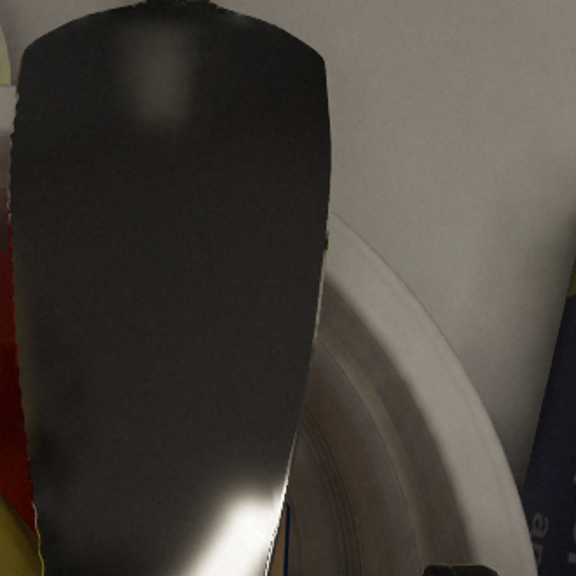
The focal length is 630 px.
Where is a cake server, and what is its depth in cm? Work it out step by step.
Location: (137, 302)
Endpoints: (13, 337), (315, 337)
Span in the image = 315 - 13 = 302 px
Real span ≈ 3.7 cm
Depth = focal length × real span / span in the image = 630 × 3.7 / 302 = 7.7 cm
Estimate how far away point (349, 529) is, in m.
0.114
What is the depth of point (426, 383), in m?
0.085
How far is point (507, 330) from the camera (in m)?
0.148
